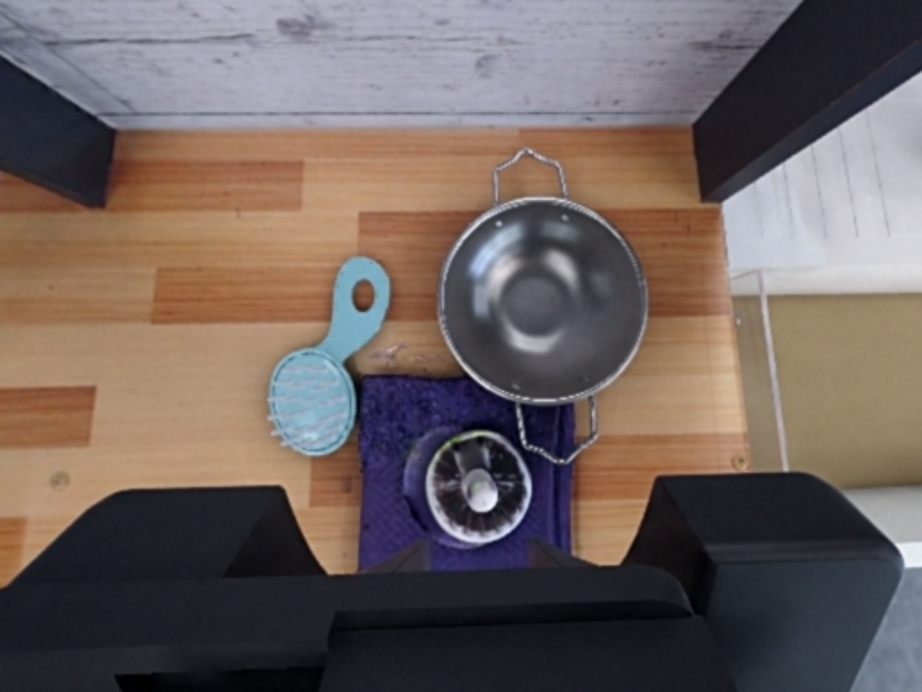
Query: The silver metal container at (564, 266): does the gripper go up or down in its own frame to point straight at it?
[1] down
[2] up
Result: [2]
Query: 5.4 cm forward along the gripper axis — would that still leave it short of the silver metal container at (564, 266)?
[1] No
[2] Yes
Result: [2]
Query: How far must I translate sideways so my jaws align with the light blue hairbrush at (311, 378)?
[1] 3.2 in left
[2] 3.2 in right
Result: [1]
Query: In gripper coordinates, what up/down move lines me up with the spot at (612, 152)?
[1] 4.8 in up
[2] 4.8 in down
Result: [1]
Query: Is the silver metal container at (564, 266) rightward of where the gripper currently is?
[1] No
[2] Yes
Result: [2]
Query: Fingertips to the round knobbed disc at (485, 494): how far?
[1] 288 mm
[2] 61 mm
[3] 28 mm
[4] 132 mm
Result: [3]
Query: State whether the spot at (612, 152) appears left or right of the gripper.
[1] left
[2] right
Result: [2]
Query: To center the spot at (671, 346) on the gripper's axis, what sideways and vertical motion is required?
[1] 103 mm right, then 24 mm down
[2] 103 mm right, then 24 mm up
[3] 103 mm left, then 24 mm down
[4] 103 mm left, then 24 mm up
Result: [2]
